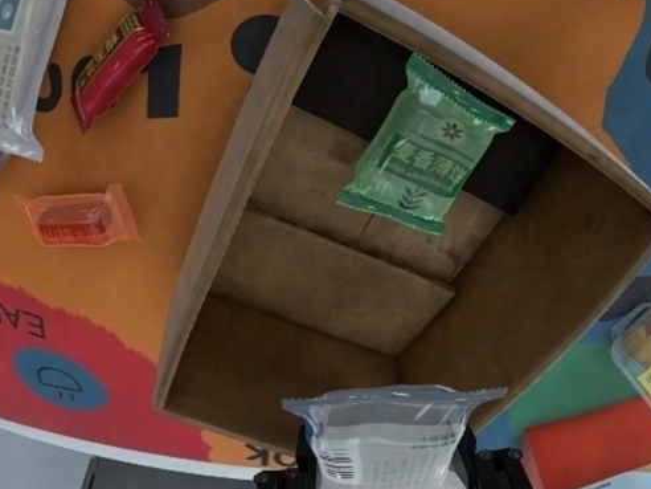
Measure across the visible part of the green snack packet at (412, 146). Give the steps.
Actual size ~ 4.9 cm
Edges: (379, 129), (468, 176)
Size in the image = sqrt((468 - 379)**2 + (176 - 129)**2) = 101 px
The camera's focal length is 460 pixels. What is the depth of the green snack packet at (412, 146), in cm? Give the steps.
Distance = focal length * actual size / size in the image = 460 * 4.9 / 101 = 22.3 cm
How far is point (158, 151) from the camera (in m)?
0.22
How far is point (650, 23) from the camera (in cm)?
19.2
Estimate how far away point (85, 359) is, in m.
0.31
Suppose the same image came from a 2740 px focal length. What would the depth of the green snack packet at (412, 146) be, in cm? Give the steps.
Distance = focal length * actual size / size in the image = 2740 * 4.9 / 101 = 132.9 cm
